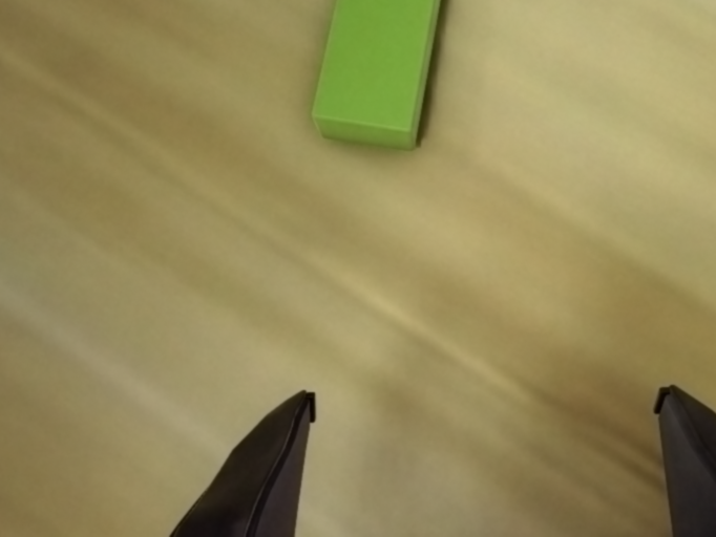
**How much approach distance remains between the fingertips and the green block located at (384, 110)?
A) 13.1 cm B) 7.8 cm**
B

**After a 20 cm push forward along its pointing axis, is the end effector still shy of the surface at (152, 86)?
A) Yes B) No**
B

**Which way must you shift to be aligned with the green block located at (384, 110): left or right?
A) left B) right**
A

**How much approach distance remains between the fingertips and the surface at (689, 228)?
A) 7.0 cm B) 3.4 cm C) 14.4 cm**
A

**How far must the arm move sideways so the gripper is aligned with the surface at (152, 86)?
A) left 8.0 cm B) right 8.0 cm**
A

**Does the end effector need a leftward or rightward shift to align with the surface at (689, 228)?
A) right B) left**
A

